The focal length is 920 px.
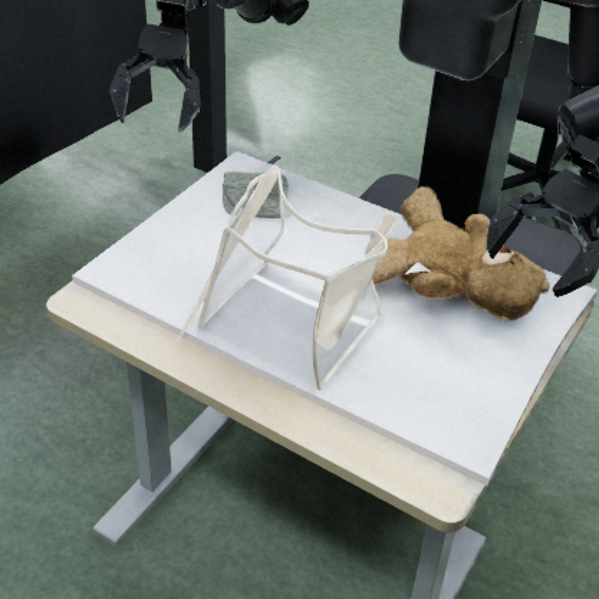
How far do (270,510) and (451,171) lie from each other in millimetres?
845

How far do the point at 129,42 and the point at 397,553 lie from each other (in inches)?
64.63

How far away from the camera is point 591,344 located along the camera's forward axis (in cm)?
248.3

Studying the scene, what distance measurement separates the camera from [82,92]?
262.6 centimetres

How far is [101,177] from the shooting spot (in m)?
2.985

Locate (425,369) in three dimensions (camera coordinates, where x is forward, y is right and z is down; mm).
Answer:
(1514, 207, 115)

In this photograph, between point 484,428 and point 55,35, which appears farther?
point 55,35

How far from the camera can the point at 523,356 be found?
5.070 ft

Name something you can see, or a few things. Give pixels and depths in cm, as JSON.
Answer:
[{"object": "brown teddy bear", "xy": [430, 269], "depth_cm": 158.4}, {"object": "clear tote bag", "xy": [285, 321], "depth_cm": 142.1}]

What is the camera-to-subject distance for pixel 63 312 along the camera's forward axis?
1.611m

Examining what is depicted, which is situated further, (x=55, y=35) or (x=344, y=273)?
(x=55, y=35)

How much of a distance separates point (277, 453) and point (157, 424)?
13.86 inches

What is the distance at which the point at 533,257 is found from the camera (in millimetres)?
2231

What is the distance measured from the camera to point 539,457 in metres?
2.184

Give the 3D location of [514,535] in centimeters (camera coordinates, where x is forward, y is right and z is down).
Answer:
(201.9, 46.9, 51.3)

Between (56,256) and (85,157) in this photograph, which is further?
(85,157)

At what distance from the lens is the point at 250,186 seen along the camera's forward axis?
151.8cm

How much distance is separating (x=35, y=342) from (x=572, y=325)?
1409 mm
